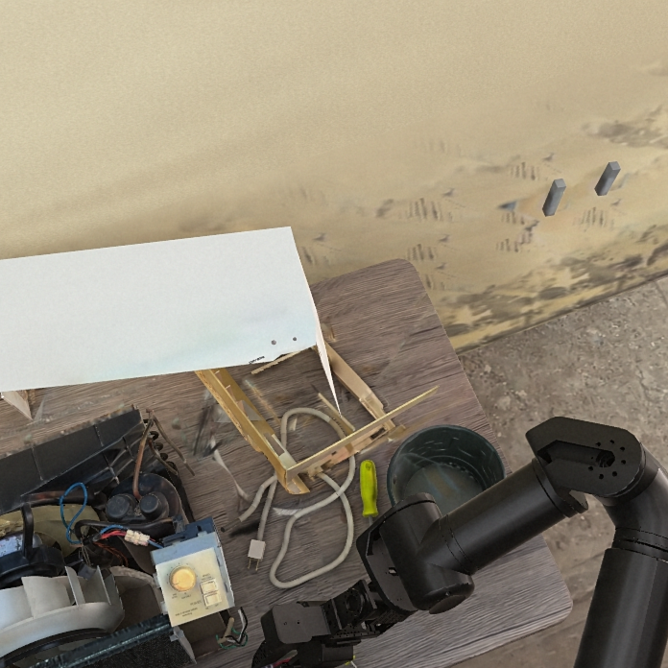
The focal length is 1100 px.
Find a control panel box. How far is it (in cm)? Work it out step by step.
Position in the image: (208, 590)
Endpoints: (171, 535), (198, 617)
Apparent size = √((198 - 171)² + (617 - 535)²) = 86 px
True size ≈ 10.9 cm
Depth = focal length × true size / apparent size = 1100 × 10.9 / 86 = 139.4 cm
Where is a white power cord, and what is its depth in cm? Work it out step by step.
Position in the image: (350, 522)
Endpoints: (294, 513), (353, 535)
Apparent size = √((353 - 294)² + (535 - 513)²) = 63 px
True size ≈ 9.5 cm
Depth = focal length × true size / apparent size = 1100 × 9.5 / 63 = 165.9 cm
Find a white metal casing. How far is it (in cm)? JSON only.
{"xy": [263, 276], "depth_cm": 155.4}
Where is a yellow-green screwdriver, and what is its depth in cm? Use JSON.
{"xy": [365, 474], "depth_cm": 169.6}
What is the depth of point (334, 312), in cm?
184.0
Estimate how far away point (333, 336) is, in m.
1.82
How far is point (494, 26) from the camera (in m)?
1.64
